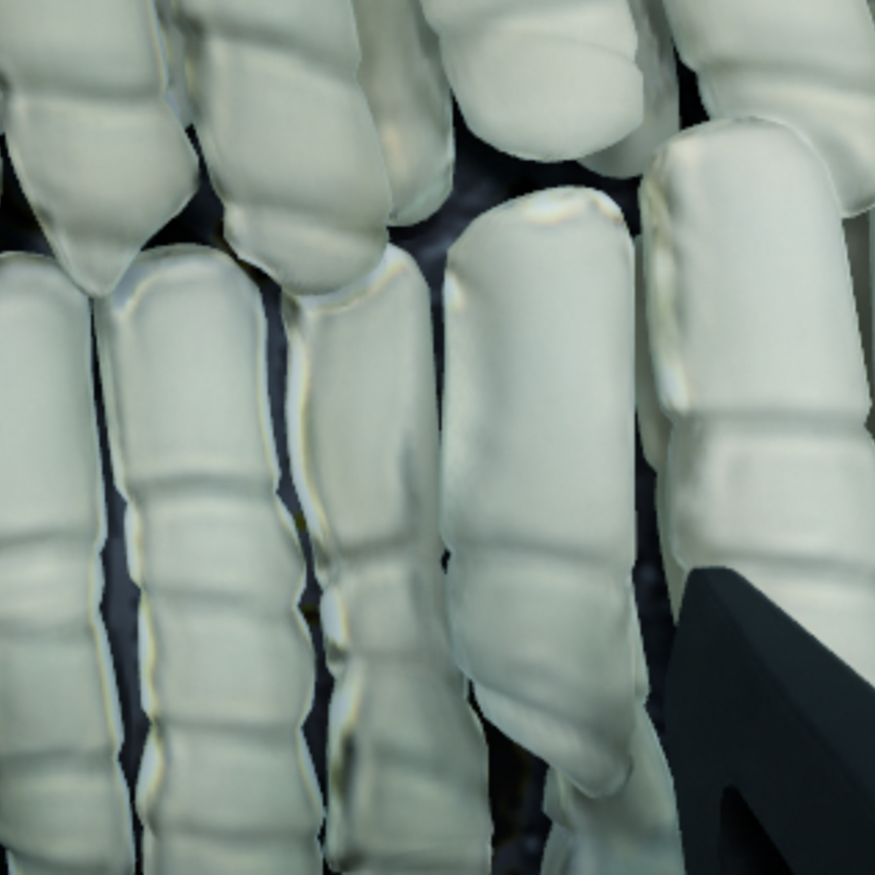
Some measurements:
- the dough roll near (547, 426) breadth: 2.1 cm
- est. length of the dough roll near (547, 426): 6.2 cm
